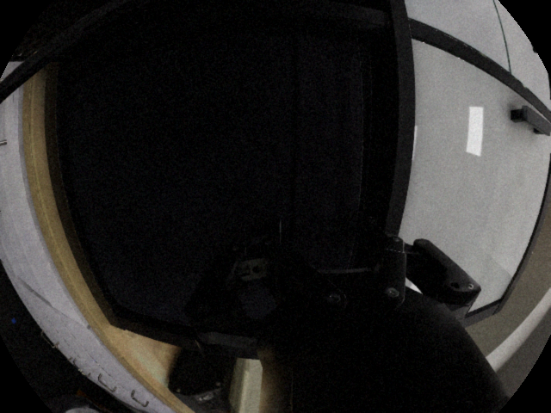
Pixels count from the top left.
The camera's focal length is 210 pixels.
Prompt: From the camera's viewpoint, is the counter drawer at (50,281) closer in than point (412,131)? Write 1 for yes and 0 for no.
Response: 0

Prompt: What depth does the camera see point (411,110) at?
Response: 12.1 centimeters.

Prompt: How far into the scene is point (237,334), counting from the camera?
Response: 6.9 centimeters.

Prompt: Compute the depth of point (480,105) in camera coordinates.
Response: 11.2 centimeters.

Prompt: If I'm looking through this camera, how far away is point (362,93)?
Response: 13.5 centimeters.

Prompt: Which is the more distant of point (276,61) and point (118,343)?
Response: Point (118,343).

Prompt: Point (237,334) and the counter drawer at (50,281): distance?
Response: 38.9 centimeters.

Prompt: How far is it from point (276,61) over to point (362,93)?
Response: 6.9 centimeters.

